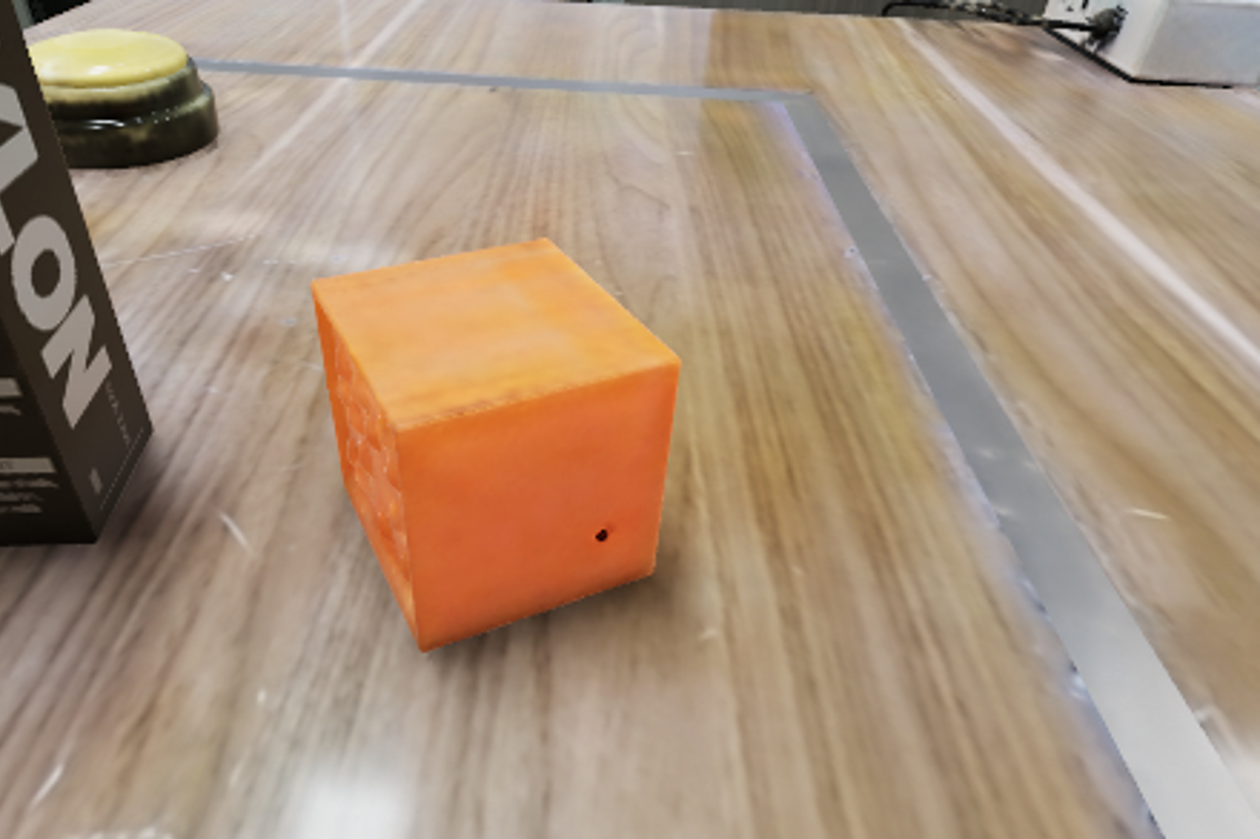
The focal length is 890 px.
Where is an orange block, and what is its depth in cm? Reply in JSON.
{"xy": [453, 382], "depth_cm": 14.8}
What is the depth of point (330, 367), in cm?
18.7
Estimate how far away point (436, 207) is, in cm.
34.5
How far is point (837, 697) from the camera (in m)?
0.166
